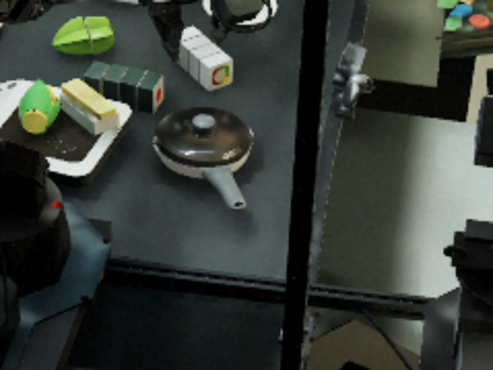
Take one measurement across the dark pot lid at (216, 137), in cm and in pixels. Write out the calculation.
Physical size ~ 11.2 cm
Edges: (155, 137), (251, 137)
Size in pixels = 251 - 155 = 96 px
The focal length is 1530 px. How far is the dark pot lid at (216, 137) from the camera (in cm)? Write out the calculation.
Depth = focal length * physical size / size in pixels = 1530 * 11.2 / 96 = 178.5 cm
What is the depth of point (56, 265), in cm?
157.2
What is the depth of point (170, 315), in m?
1.631
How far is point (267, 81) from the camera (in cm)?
197.4
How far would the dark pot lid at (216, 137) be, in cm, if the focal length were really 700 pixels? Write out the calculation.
Depth = focal length * physical size / size in pixels = 700 * 11.2 / 96 = 81.7 cm
